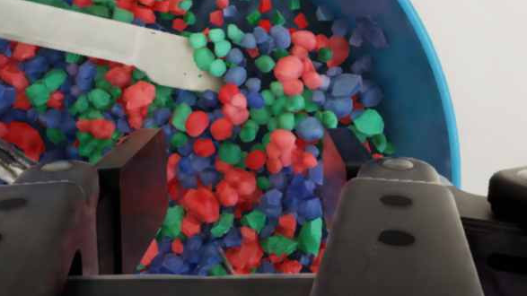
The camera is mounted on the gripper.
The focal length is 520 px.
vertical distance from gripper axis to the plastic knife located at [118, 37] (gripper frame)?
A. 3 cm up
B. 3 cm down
A
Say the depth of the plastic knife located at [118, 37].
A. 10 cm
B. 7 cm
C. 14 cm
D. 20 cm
C
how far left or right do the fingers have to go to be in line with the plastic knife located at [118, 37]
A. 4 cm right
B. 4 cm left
B
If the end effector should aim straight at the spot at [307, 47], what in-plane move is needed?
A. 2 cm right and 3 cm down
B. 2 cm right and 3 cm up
B
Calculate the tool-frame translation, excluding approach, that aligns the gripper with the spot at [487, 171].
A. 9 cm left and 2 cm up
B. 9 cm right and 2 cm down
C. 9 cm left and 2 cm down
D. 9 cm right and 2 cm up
B
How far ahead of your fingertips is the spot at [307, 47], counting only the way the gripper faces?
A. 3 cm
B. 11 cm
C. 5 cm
A
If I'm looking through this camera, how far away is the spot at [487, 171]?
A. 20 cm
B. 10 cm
A
